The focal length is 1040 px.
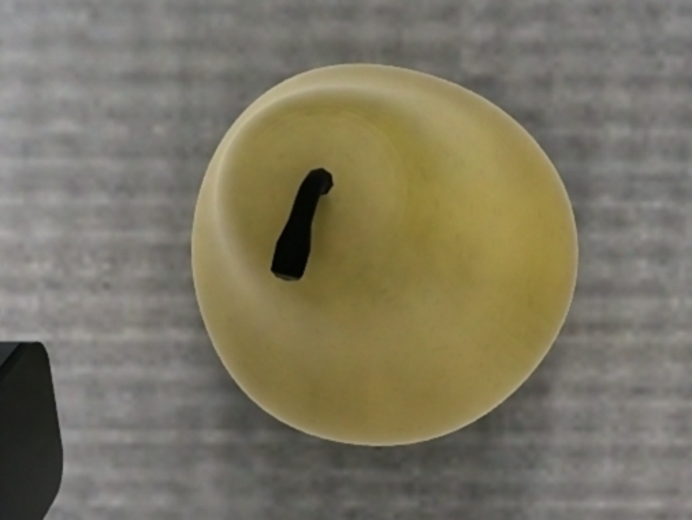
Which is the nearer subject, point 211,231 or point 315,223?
point 315,223

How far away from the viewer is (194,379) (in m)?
0.245

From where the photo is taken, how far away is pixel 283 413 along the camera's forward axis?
198 mm

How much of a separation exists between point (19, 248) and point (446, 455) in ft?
0.361

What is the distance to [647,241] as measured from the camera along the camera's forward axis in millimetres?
238

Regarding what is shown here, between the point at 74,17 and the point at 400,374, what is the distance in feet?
0.404

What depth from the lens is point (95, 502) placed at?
9.72 inches

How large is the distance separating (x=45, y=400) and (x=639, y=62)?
160 millimetres

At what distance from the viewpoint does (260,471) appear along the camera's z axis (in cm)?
24.4

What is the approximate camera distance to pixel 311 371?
18.0 cm

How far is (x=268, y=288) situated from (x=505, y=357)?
0.051 metres

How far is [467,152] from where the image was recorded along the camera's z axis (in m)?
0.168

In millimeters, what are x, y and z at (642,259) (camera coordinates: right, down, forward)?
(69, 0, 238)

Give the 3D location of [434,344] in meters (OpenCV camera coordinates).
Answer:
(0.015, 0.014, 0.172)

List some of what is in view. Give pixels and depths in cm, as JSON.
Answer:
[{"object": "yellow fruit", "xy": [350, 304], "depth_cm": 15.4}]

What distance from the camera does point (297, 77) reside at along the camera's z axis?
20.1 centimetres

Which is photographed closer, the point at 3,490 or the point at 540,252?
the point at 3,490

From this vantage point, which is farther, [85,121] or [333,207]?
[85,121]
